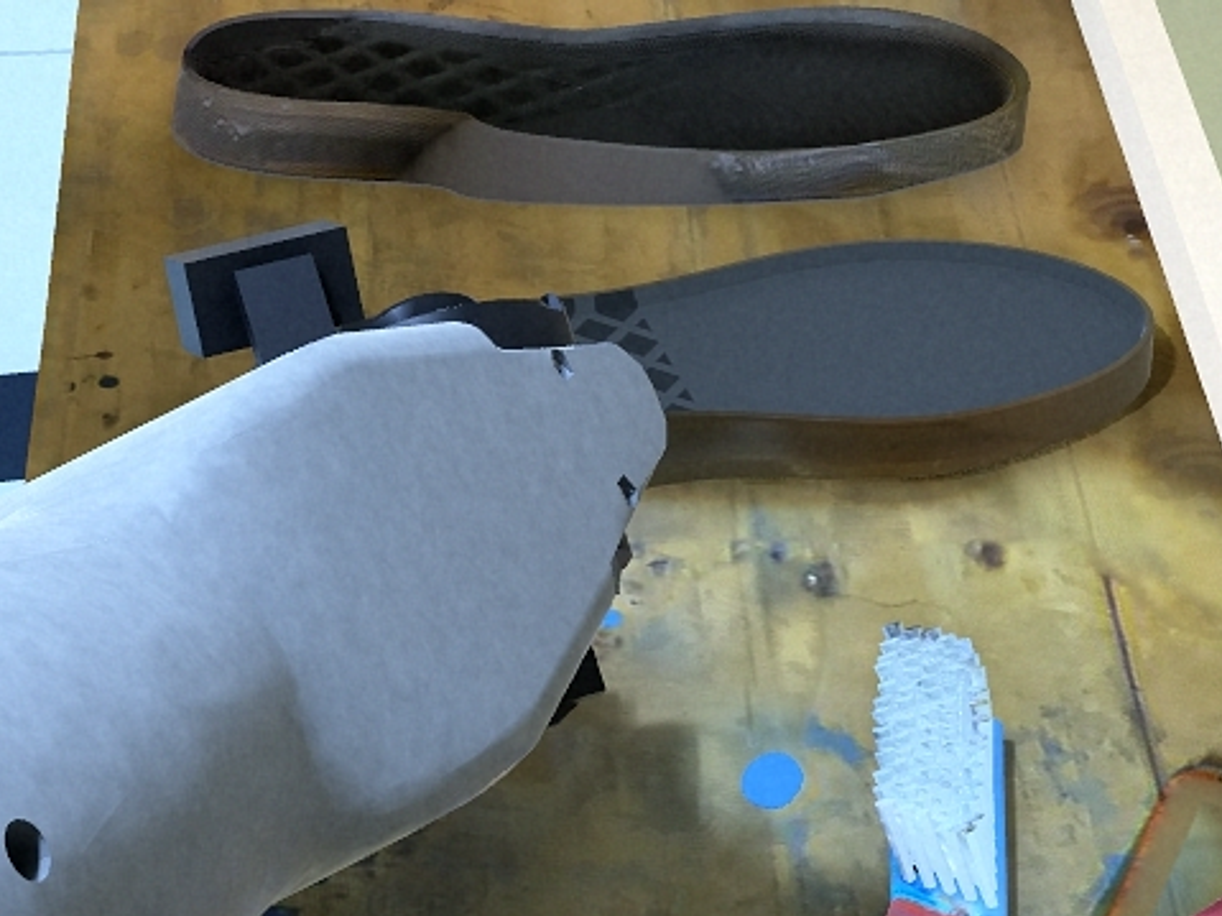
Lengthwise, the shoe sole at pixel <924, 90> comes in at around 1 ft.
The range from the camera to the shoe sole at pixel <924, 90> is 5 ft.
